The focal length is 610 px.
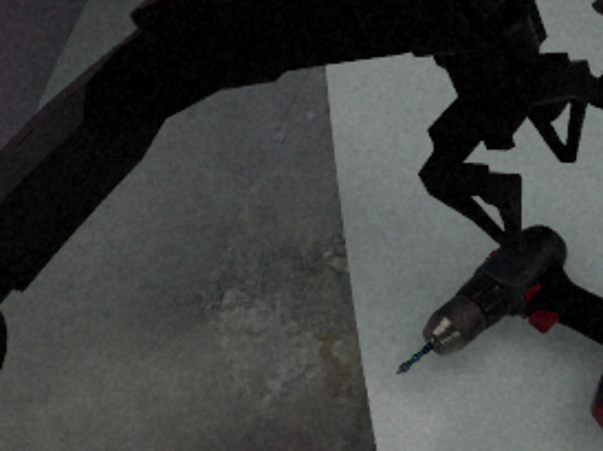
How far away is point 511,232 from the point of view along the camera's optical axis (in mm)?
393

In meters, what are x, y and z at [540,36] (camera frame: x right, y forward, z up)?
(0.153, 0.364, 0.126)

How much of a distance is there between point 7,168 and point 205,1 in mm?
199

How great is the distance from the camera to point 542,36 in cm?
36.6

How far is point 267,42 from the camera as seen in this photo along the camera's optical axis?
0.47 meters

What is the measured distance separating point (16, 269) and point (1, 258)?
15 mm

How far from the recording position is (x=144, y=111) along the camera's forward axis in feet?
1.82

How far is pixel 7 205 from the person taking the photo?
1.373 ft

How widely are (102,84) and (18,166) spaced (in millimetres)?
111

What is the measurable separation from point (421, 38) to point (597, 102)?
0.375 feet

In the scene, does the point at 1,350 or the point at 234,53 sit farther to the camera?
the point at 234,53

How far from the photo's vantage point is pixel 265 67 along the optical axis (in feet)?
1.62

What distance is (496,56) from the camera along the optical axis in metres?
0.35

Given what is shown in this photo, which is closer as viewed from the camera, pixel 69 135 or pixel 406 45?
pixel 406 45

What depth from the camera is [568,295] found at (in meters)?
0.51

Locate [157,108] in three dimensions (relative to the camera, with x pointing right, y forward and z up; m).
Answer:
(-0.143, 0.578, 0.110)
